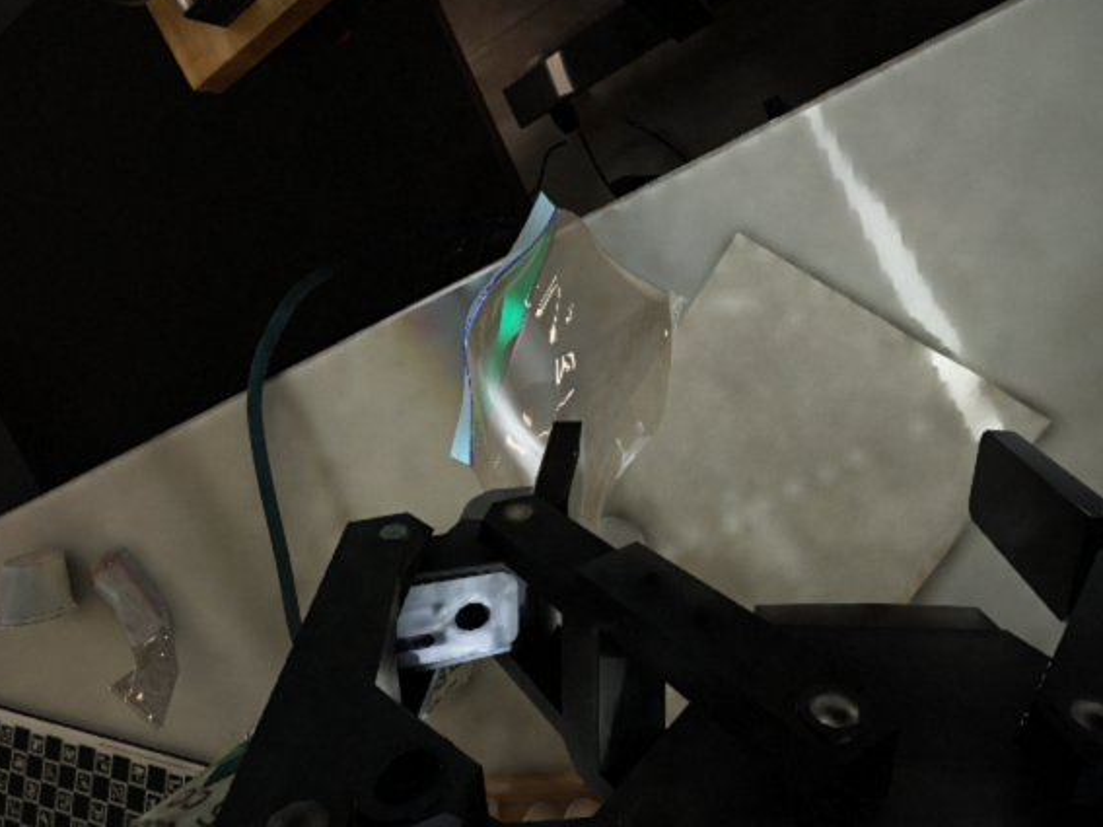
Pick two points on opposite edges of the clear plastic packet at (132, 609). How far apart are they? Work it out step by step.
Actual size ≈ 13.8 cm
Endpoints: (121, 543), (152, 727)
Apparent size = sqrt((152 - 121)^2 + (727 - 543)^2) = 187 px
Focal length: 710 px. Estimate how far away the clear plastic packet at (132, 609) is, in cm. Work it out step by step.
Depth = focal length * actual size / apparent size = 710 * 13.8 / 187 = 52.4 cm
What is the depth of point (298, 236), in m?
1.479
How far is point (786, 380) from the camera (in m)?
0.354
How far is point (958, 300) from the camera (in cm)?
32.3
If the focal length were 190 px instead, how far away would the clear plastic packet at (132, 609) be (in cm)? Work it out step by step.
Depth = focal length * actual size / apparent size = 190 * 13.8 / 187 = 14.0 cm
